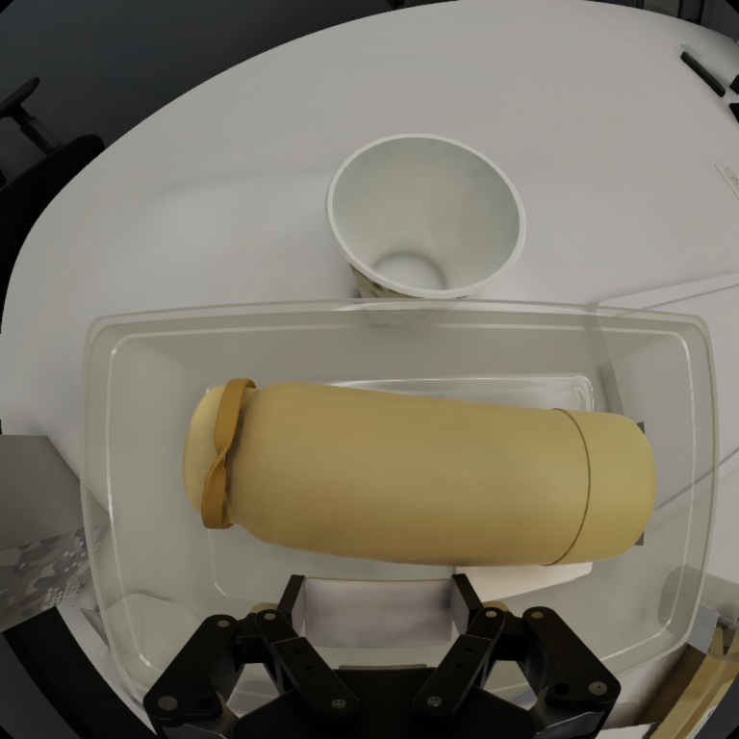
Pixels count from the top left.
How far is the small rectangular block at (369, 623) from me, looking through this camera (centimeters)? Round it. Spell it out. Fifteen centimetres
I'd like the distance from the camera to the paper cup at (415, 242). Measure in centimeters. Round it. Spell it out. Twenty-three centimetres
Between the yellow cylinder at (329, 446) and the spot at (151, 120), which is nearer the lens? The yellow cylinder at (329, 446)
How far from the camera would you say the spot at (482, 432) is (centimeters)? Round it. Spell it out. Fifteen centimetres
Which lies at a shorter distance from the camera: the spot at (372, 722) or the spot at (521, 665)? The spot at (372, 722)
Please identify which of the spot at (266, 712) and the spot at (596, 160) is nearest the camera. The spot at (266, 712)
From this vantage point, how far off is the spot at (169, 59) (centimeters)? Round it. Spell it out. Seventy-eight centimetres
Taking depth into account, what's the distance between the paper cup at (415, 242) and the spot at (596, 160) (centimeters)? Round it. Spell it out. Twenty-five centimetres
